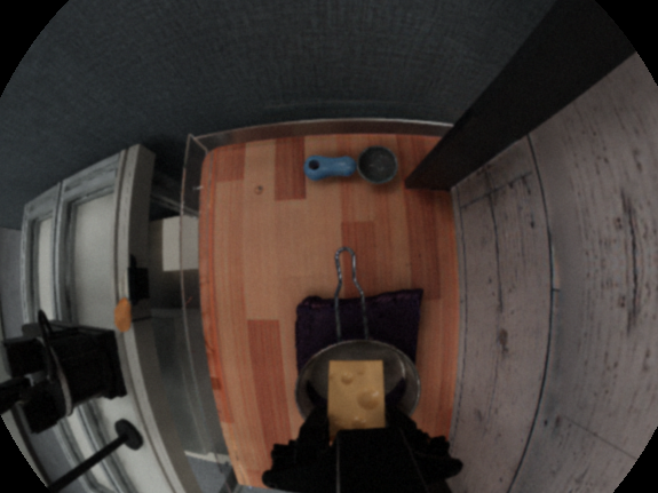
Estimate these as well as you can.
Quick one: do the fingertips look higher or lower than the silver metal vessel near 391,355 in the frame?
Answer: lower
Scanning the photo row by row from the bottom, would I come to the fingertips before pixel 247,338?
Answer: yes
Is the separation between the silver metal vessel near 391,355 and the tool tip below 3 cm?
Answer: no
